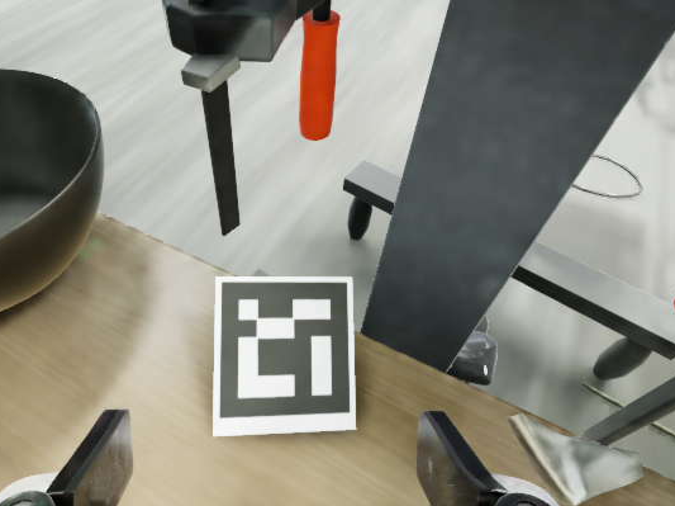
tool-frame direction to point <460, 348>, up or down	down
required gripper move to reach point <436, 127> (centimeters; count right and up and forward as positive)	(+10.5, +10.7, +16.6)
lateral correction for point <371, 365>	right
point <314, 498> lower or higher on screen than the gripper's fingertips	lower
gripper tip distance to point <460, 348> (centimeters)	32.0
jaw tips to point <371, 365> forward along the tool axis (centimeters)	7.6
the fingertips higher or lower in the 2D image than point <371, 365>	lower
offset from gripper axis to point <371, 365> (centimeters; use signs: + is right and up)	(+4.9, -1.7)
